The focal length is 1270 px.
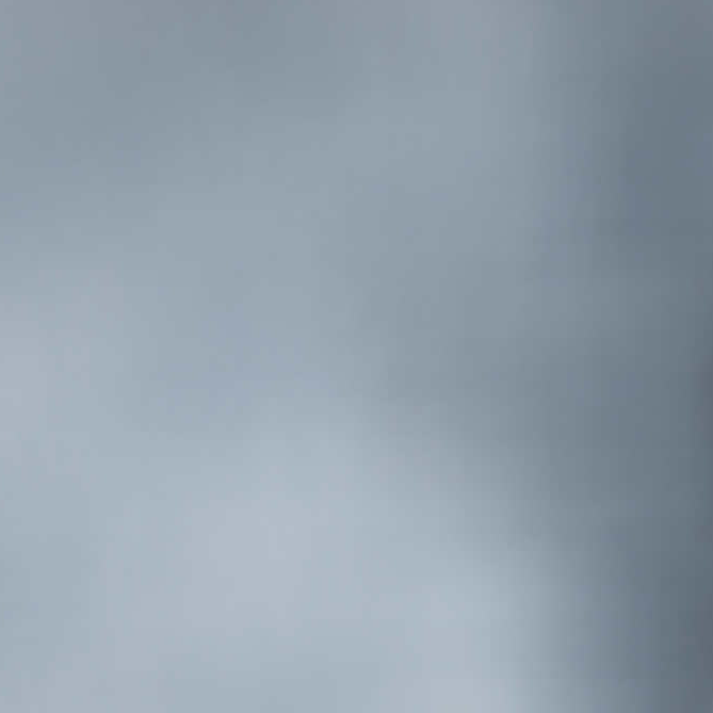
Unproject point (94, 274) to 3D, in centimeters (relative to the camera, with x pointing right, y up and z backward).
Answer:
(-1.5, 0.5, -7.5)

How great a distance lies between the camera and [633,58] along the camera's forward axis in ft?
0.232

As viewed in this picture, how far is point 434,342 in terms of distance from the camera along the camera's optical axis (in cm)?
7.6

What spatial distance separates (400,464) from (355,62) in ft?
0.081

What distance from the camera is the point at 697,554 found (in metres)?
0.081

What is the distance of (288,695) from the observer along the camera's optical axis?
8.4 centimetres

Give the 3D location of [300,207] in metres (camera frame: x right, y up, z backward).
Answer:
(-0.003, 0.009, -0.073)

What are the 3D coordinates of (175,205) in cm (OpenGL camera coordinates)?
(-1.0, 0.9, -7.3)

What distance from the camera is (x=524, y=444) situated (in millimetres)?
78

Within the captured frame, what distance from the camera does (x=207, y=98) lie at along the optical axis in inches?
2.80

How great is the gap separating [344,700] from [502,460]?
20mm

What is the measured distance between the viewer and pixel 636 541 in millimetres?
81

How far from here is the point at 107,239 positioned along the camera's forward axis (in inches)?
2.91

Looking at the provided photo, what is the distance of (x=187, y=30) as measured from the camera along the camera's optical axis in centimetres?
7.0

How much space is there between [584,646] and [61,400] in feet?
0.121
